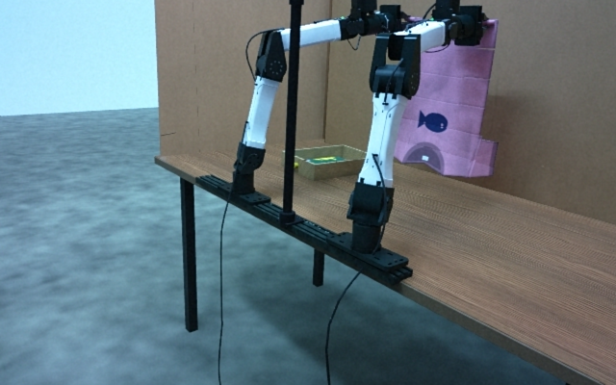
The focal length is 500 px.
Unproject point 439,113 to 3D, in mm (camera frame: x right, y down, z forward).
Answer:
(404, -244, 1541)

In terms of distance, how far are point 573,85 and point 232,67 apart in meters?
1.23

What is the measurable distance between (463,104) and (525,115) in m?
0.23

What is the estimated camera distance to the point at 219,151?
206.2 cm

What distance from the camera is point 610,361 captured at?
0.80m

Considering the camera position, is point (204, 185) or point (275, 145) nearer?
point (204, 185)

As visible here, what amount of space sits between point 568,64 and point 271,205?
941 millimetres

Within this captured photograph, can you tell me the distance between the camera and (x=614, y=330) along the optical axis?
0.88 meters

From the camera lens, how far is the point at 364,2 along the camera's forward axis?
143.2 centimetres

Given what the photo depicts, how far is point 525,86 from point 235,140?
1138 mm

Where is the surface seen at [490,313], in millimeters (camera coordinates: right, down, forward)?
(335, 222, 921)

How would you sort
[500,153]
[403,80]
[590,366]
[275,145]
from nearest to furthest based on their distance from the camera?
1. [590,366]
2. [403,80]
3. [500,153]
4. [275,145]

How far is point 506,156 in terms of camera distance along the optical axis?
64.30 inches

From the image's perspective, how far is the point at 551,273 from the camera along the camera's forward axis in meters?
1.09

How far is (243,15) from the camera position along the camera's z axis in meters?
1.99

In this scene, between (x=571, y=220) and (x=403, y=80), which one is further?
(x=571, y=220)

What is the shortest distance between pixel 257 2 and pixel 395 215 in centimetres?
111.8

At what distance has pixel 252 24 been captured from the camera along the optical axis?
2.03m

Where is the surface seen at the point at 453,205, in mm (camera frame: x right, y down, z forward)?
(441, 39, 1515)

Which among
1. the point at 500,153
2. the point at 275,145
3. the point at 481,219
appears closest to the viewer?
the point at 481,219

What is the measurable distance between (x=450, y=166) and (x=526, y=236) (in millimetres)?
326

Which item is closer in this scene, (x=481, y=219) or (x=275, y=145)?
(x=481, y=219)

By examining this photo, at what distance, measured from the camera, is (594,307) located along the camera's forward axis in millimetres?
957
